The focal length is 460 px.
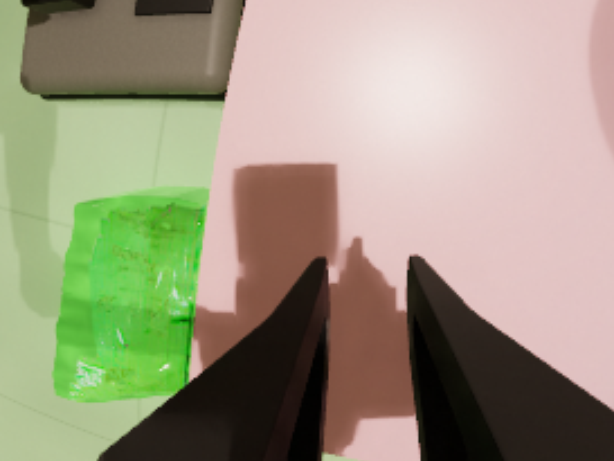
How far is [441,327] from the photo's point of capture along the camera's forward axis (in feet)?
0.235

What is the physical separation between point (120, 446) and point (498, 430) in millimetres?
43

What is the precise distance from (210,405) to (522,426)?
0.038m

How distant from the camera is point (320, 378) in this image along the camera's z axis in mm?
98

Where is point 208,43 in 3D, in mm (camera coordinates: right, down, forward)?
(-173, -317, 734)

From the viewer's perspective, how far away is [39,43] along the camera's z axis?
76.3cm

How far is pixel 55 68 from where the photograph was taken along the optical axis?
2.524ft

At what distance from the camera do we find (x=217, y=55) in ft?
2.431

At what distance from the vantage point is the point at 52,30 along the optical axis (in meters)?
0.756

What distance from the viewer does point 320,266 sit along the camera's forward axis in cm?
10.3

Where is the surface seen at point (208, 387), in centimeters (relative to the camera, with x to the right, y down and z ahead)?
(-1.3, 2.1, 5.9)

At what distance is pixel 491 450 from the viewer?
0.045 metres

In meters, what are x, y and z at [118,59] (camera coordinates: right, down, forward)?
(-0.348, -0.306, 0.754)

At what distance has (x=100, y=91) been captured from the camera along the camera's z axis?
79.6 centimetres
